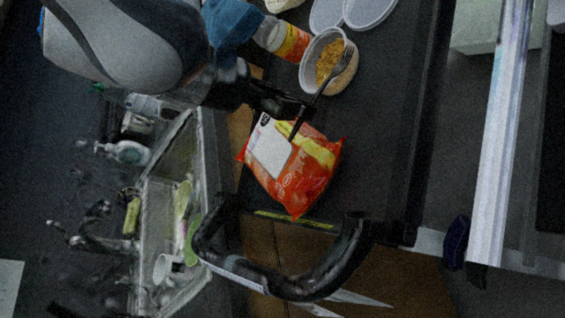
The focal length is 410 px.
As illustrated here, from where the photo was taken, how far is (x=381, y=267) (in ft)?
3.650

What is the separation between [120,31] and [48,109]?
4.515ft

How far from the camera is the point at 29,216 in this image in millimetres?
1230

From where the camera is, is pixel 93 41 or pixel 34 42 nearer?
pixel 93 41

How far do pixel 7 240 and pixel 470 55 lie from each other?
4.230ft

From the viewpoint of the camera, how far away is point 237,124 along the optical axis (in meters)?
1.100

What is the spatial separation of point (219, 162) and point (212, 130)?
0.108m

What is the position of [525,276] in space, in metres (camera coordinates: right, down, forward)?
(0.677, 0.328, 1.153)

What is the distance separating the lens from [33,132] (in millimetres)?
1396

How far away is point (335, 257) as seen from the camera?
48.6 centimetres

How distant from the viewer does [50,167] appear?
1.361 metres

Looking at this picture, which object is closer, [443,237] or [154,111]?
[443,237]

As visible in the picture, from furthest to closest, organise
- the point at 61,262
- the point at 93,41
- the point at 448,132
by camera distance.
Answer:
the point at 61,262
the point at 448,132
the point at 93,41

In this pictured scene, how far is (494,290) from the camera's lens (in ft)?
3.970

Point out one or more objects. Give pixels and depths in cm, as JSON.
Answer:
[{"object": "soap bottle", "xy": [124, 150], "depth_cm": 131.0}, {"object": "fork", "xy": [340, 68], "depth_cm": 60.8}, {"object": "yellow green sponge", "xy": [131, 215], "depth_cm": 128.9}]

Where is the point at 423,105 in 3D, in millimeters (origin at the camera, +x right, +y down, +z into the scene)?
(184, -70, 543)

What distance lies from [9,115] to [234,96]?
48.02 inches

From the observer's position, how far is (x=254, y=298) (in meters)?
0.811
